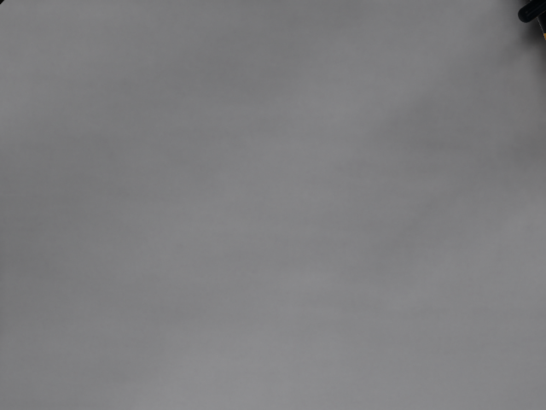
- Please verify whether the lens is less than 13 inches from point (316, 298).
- Yes.
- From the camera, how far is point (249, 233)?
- Depth: 8.2 inches.
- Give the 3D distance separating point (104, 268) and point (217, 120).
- Just about 3.0 inches.
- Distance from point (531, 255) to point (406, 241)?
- Somewhere around 1.9 inches.
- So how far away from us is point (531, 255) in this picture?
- That's 8.0 inches.
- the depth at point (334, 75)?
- Roughly 7.6 inches from the viewpoint.
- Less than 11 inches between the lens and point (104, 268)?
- Yes.
